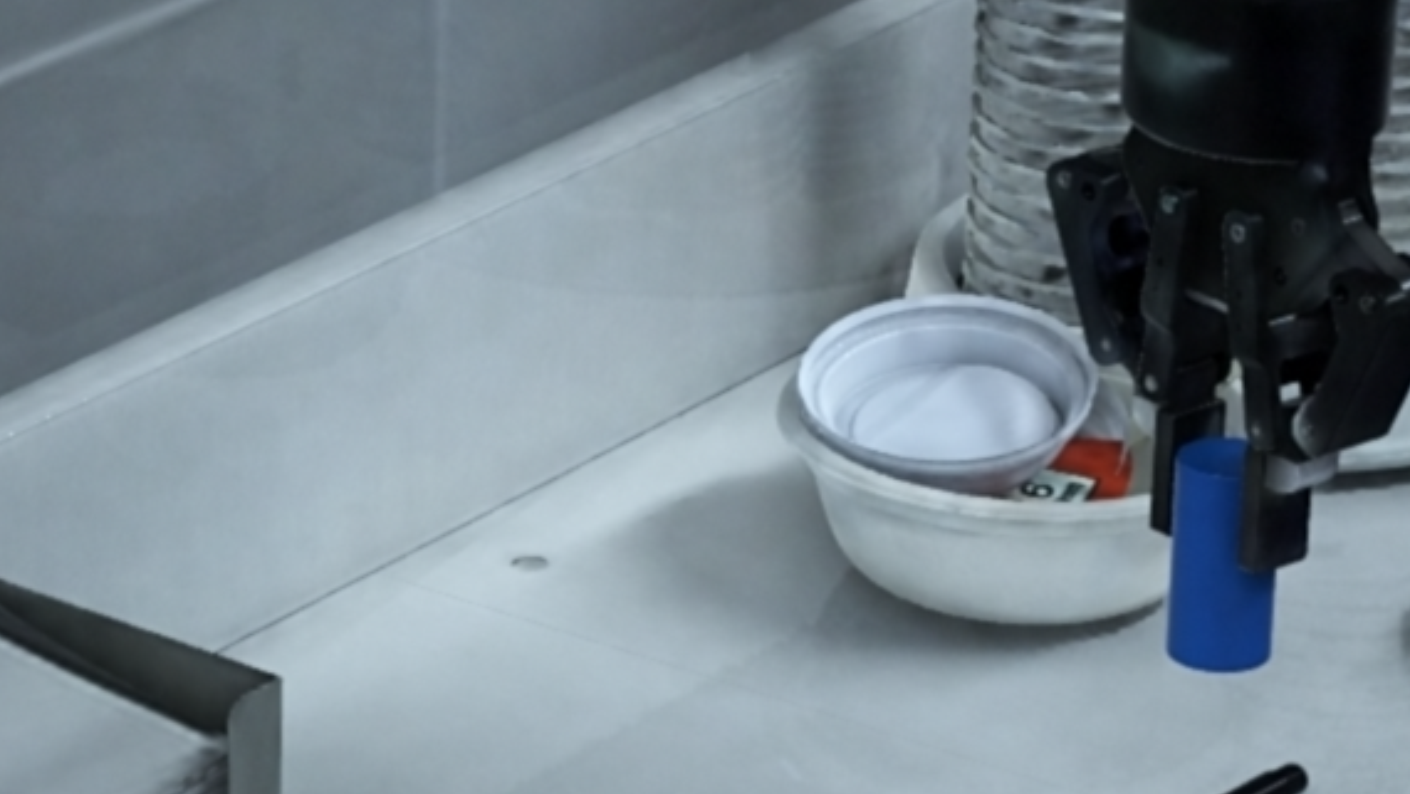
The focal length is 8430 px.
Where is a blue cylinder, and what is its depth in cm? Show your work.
Pixel: (1215, 634)
Opposite edges: (1217, 672), (1230, 438)
Size in pixels = sqrt((1230 - 1217)**2 + (672 - 438)**2) = 234 px
Real size ~ 6.5 cm
Depth = focal length * real size / size in pixels = 8430 * 6.5 / 234 = 234.2 cm
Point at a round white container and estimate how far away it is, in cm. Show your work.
Pixel: (889, 411)
Opposite edges: (805, 353), (1082, 422)
Size in pixels = sqrt((1082 - 805)**2 + (422 - 353)**2) = 285 px
Real size ~ 9.2 cm
Depth = focal length * real size / size in pixels = 8430 * 9.2 / 285 = 272.1 cm
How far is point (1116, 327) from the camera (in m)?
2.35
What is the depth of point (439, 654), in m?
2.56
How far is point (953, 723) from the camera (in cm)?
252.7
